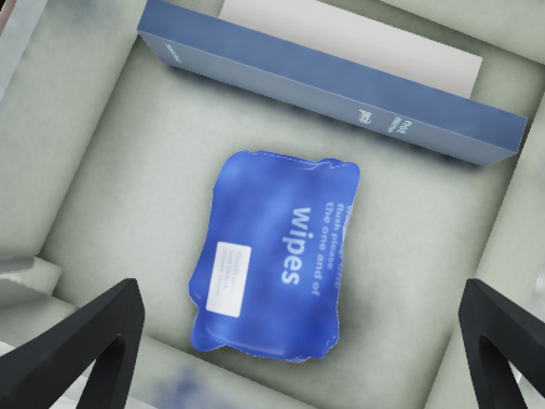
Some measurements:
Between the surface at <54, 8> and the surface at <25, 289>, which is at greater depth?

the surface at <25, 289>

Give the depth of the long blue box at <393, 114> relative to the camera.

0.203 metres

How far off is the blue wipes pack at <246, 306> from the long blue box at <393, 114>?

0.114 metres

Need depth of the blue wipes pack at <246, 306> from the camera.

0.218 metres

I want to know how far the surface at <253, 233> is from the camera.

0.222 metres

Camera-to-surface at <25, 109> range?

0.193 metres

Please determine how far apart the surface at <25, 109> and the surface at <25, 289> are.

0.084 metres

